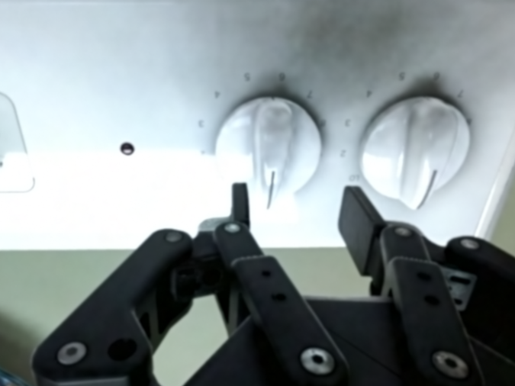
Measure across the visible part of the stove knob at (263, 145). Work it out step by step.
Physical size ≈ 5.1 cm
Endpoints: (225, 120), (310, 176)
Size in the image = sqrt((310 - 225)^2 + (176 - 120)^2) = 102 px
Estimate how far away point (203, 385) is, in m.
0.074
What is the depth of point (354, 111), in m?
0.186
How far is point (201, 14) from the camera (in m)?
0.165
